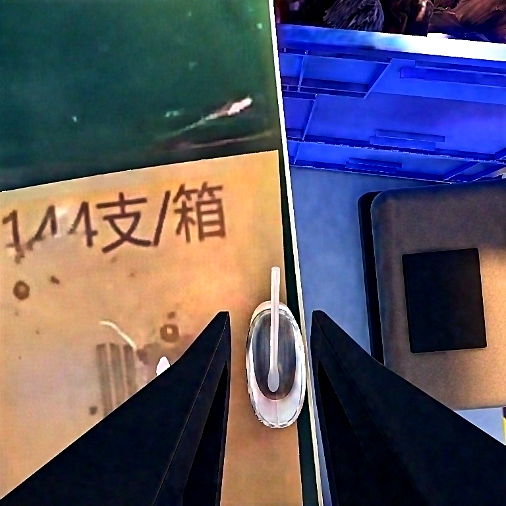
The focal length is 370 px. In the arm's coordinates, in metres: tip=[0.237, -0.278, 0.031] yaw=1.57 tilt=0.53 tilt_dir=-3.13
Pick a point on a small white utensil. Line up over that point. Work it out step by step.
Small white utensil: at (275, 298)
Where the gripper would land: (267, 298)
Offset right in the image ≈ 0.003 m
Offset up in the image ≈ 0.005 m
Image right, in the arm's axes = (cos(yaw), sin(yaw)) = (cos(1.57), sin(1.57)) = (0.001, 1.000)
Image up, in the arm's axes = (-sin(yaw), cos(yaw)) = (-1.000, 0.001)
Move = offset right × image right + offset up × image up = 0.003 × (0.001, 1.000) + 0.005 × (-1.000, 0.001) = (-0.005, 0.003) m
Goal = tip + move = (0.237, -0.278) + (-0.005, 0.003) = (0.232, -0.275) m
Distance to move = √((-0.005)² + 0.003²) = 0.006 m
Lined up before moving (within 0.02 m)? 0.006 < 0.02, so yes
